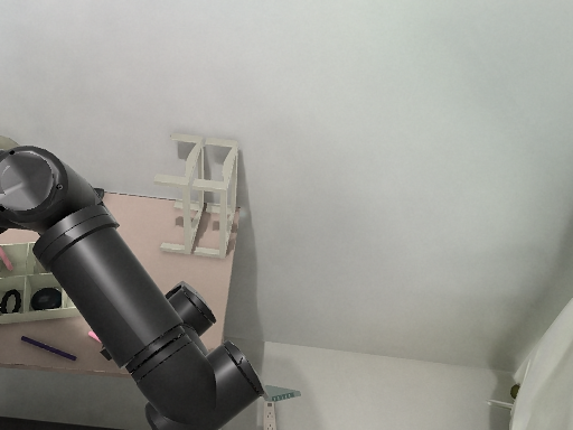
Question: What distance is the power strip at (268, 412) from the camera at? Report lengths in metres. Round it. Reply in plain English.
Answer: From where the picture was taken, the power strip at (268, 412) is about 1.8 metres away.

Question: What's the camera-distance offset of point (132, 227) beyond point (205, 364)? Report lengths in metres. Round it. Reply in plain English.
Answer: The depth of point (132, 227) exceeds that of point (205, 364) by 0.8 metres.

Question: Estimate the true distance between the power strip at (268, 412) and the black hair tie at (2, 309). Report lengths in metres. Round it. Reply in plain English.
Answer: distance from the power strip at (268, 412) to the black hair tie at (2, 309) is roughly 0.8 metres

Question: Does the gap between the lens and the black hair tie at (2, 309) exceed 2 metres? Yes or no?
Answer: no

